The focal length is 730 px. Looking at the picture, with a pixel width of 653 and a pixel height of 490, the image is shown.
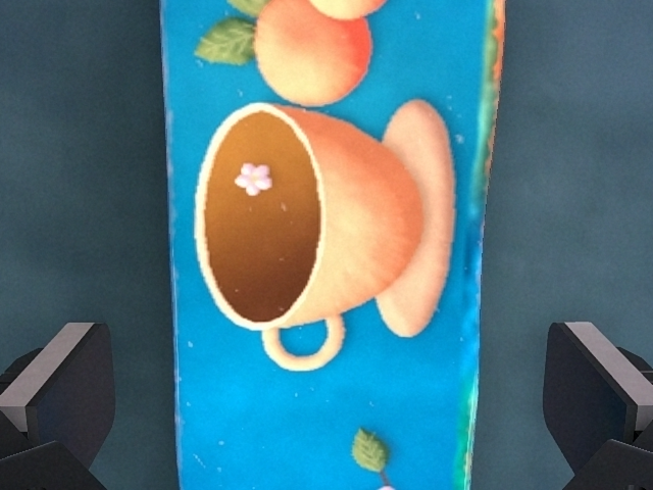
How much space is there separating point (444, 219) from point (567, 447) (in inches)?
1.93

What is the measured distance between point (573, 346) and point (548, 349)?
0.58 inches

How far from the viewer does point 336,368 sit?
0.126m

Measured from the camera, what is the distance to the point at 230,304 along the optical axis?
122mm

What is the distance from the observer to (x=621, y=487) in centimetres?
7.6

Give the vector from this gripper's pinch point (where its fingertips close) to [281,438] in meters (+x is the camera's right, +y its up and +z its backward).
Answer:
(-0.009, -0.011, 0.021)

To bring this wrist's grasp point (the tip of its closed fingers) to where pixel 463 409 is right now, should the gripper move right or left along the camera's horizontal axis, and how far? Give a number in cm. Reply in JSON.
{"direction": "right", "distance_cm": 2.3}

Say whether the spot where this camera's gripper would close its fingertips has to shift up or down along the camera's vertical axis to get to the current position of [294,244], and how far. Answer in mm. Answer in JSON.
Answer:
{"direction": "up", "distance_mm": 23}

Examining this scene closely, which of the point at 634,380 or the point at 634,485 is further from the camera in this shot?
the point at 634,380

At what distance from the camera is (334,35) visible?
0.110 m

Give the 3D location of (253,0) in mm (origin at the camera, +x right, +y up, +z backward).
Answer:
(-11, 36, -109)

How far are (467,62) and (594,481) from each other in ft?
0.207

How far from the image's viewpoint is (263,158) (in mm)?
116

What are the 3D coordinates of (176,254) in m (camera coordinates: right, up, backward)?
(-0.024, -0.002, -0.118)

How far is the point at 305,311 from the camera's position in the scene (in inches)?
4.87

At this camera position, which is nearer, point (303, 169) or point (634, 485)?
point (634, 485)

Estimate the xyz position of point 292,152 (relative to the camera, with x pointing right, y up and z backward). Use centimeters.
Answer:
(-0.5, 1.5, -11.6)

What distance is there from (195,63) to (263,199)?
0.023 metres

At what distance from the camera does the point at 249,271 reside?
0.121 metres

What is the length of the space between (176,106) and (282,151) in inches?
0.70

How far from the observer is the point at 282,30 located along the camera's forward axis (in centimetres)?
11.0

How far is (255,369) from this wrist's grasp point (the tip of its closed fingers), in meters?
0.028

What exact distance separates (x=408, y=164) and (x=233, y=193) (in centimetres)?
2.8

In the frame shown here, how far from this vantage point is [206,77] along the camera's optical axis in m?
0.112
